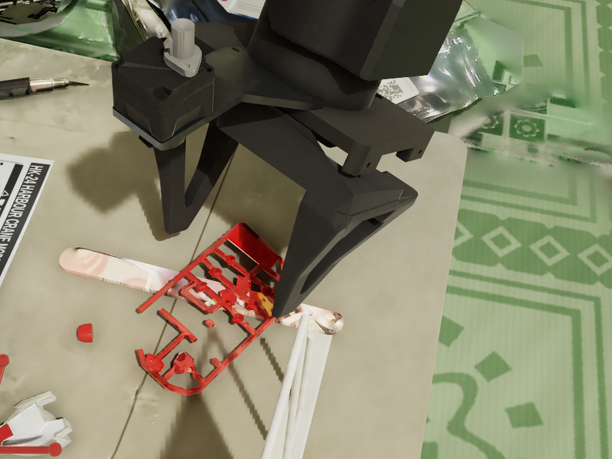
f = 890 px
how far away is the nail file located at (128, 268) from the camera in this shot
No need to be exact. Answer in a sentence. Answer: The distance between the lens and the nail file located at (128, 268) is 0.44 meters.
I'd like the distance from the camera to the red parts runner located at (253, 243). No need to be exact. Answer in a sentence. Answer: The distance from the camera to the red parts runner located at (253, 243) is 0.44 meters.
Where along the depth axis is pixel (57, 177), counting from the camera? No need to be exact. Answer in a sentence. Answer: From the viewpoint of this photo, pixel (57, 177) is 0.48 meters away.
